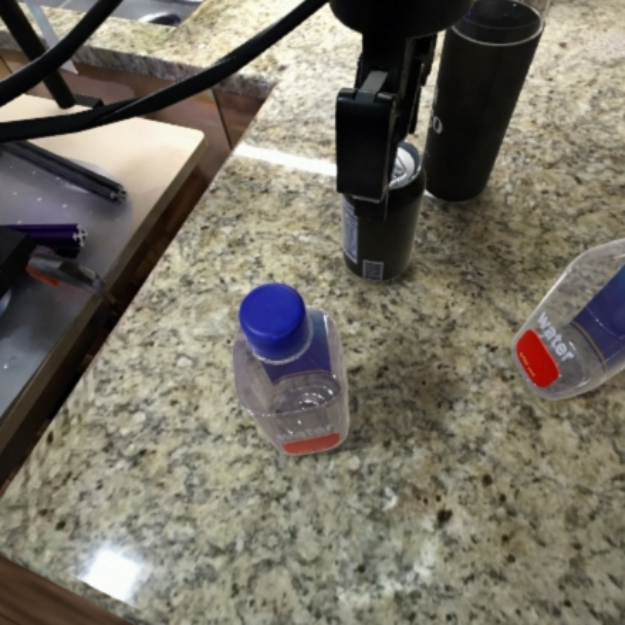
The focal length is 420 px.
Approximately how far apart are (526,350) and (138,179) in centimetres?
50.6

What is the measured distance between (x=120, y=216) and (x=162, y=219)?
572mm

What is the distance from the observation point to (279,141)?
19.99 inches

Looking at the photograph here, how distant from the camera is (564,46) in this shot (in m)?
0.554

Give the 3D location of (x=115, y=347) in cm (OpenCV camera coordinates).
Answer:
(-17.9, 3.1, 39.2)

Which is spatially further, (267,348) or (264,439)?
(264,439)

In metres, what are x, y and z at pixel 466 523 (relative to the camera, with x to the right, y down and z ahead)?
(0.109, 0.149, 0.300)

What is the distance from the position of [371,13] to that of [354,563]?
1.074 feet

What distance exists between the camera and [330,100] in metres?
0.538

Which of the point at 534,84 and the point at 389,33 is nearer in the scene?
the point at 389,33

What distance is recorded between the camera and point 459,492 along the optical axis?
1.016 feet

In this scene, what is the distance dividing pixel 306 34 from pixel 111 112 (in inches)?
23.05

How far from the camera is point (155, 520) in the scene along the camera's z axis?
32.0cm

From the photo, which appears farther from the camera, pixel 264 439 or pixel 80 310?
pixel 80 310

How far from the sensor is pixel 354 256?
0.370m

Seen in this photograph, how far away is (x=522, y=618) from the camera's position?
10.71 inches

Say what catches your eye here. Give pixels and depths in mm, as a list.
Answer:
- black bottle (499, 19): 282 mm
- transparent bottle (612, 286): 225 mm

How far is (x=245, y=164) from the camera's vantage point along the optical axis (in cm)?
49.4
